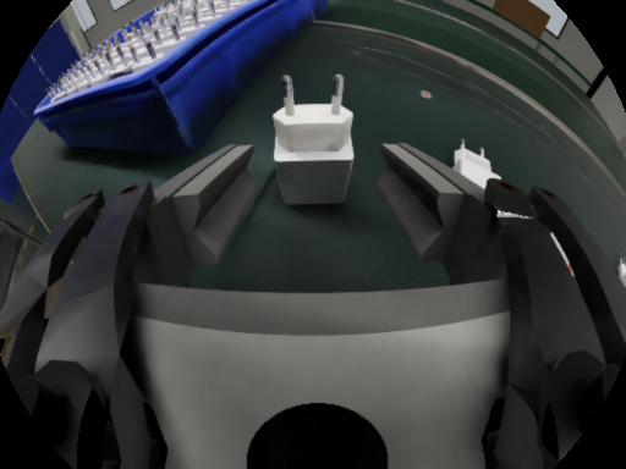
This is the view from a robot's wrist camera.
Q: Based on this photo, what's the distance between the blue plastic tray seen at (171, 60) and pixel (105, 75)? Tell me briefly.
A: Just about 3.8 inches.
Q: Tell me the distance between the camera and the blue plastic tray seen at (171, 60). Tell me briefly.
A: Estimated at 3.4 inches.
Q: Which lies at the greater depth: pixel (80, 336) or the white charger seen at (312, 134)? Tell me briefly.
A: The white charger seen at (312, 134).
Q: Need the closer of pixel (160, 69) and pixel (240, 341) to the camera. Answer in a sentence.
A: Pixel (240, 341) is closest.
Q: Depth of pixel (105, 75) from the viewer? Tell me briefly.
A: About 4.0 inches from the camera.
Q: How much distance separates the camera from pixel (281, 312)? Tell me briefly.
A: 0.8 inches, roughly.
